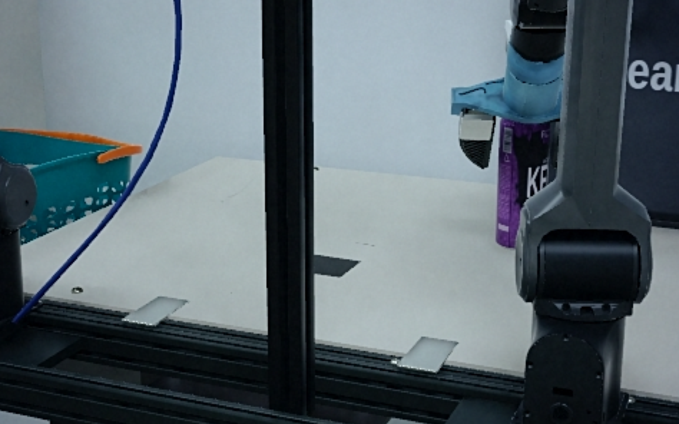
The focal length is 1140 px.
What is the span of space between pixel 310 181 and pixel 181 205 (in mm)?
610

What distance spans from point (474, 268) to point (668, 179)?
289 mm

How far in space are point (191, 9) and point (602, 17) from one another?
98.6 centimetres

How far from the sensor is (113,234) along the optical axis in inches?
53.29

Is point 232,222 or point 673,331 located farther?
point 232,222

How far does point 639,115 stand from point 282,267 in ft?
2.005

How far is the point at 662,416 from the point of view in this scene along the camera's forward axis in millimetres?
910

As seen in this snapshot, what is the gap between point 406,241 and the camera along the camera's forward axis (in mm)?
1327

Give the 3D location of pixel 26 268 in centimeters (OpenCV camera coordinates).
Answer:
(-33.9, 6.1, 123.4)

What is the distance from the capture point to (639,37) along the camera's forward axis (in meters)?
1.311

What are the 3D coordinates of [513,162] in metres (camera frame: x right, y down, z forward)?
(0.193, -0.055, 1.263)

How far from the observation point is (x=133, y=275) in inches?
47.72

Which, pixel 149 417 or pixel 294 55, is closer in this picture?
pixel 294 55

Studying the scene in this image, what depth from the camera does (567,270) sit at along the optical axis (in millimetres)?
851

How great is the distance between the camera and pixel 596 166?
2.732 feet

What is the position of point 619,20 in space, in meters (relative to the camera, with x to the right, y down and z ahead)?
(0.196, -0.134, 0.798)

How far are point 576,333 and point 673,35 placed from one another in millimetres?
573

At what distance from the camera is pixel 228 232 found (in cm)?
135.9

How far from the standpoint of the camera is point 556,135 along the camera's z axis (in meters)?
1.249

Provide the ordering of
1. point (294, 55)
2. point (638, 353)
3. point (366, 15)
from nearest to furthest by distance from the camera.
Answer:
1. point (294, 55)
2. point (638, 353)
3. point (366, 15)

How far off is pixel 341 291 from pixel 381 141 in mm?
495

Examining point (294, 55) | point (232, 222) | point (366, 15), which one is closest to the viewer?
point (294, 55)

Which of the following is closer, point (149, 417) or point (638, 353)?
point (149, 417)
